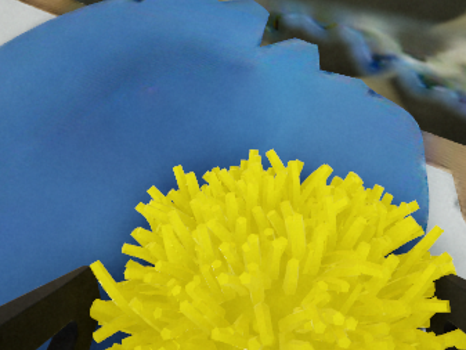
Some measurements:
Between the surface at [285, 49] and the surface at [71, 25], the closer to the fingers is the surface at [285, 49].
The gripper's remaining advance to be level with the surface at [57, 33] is 11.6 cm.
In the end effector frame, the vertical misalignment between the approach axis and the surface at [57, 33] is 5.3 cm up.
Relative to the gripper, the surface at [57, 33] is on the left.
